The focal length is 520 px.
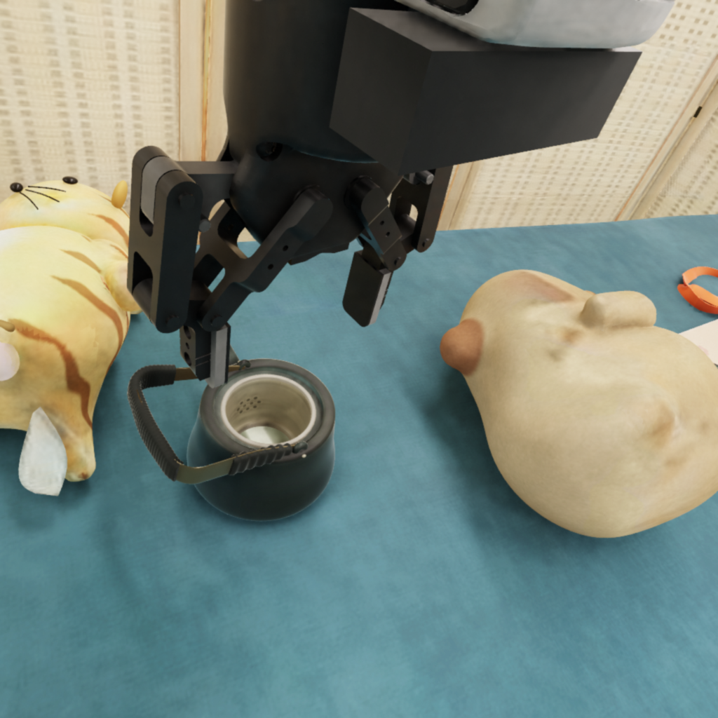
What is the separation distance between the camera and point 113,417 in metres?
0.35

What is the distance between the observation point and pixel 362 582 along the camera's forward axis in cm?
31.1

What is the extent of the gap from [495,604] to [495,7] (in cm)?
31.2

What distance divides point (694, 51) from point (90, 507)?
4.124 feet

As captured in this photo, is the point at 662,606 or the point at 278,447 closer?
the point at 278,447

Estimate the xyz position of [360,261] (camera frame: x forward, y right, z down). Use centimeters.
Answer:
(27.3, 0.1, -5.1)

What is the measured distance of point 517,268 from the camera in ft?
2.01

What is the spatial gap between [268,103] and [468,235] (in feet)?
1.69

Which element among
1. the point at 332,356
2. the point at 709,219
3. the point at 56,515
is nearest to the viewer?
the point at 56,515

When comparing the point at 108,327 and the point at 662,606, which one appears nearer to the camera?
the point at 108,327

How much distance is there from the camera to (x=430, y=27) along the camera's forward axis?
113mm

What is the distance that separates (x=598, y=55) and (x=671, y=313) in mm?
565

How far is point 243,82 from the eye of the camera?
0.16 metres

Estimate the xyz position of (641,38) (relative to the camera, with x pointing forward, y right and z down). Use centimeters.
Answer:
(12.9, 7.0, -7.9)

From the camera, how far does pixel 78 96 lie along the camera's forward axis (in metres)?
0.66

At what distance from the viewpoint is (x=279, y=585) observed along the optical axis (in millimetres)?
299

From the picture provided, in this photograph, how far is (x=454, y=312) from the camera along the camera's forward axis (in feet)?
1.72
